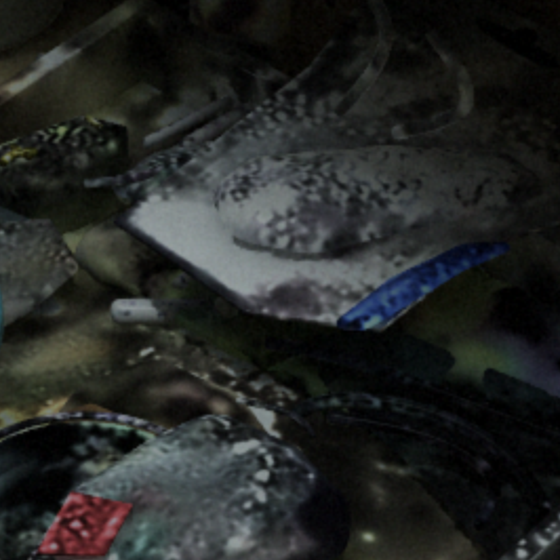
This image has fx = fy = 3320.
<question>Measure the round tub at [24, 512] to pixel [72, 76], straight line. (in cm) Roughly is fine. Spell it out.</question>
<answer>nineteen centimetres</answer>
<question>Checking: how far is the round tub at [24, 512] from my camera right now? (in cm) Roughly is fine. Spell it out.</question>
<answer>ninety-three centimetres</answer>
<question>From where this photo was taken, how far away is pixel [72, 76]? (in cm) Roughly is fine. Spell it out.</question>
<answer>one hundred eight centimetres</answer>
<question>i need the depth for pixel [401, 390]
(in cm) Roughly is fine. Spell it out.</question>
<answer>ninety-nine centimetres</answer>
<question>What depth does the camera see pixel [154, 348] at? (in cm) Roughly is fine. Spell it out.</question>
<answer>one hundred one centimetres</answer>
